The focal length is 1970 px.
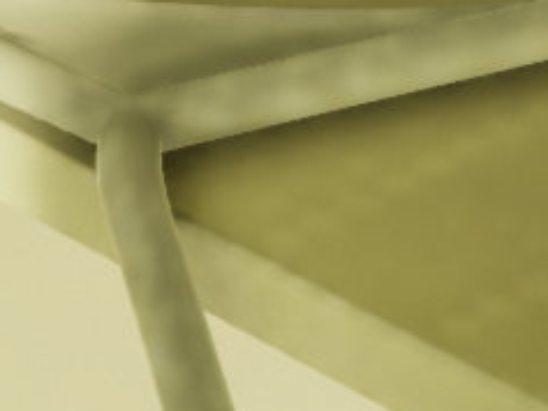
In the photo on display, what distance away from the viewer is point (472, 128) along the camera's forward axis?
214 millimetres

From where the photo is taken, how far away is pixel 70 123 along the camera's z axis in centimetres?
20.5

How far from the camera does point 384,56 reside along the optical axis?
210 millimetres

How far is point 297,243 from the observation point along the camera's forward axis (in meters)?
0.201

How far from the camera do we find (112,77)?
0.209 metres

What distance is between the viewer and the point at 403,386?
0.198 metres
